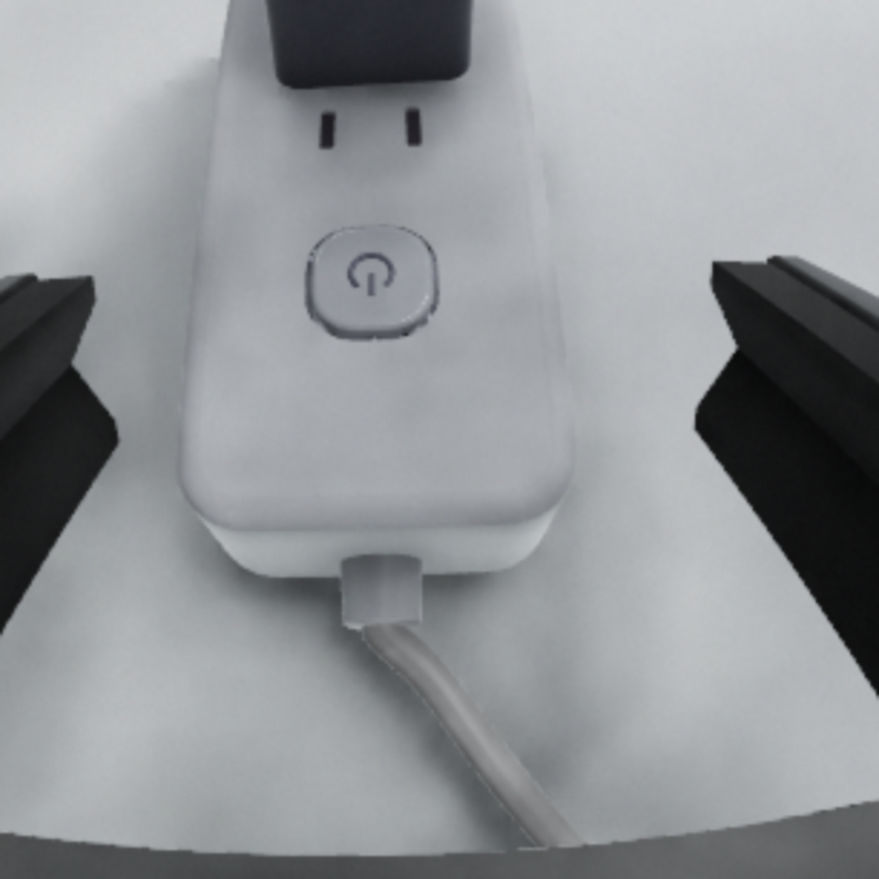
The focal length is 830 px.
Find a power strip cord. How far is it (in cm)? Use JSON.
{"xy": [544, 817], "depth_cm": 10.2}
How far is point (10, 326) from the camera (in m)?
0.074
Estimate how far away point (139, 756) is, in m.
0.116
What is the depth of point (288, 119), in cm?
11.8
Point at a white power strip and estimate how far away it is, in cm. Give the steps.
Location: (305, 377)
Endpoints: (189, 289), (557, 271)
Size in pixels = sqrt((557 - 189)^2 + (289 - 271)^2) = 368 px
Real size: about 4.9 cm
Distance = focal length * real size / size in pixels = 830 * 4.9 / 368 = 11.1 cm
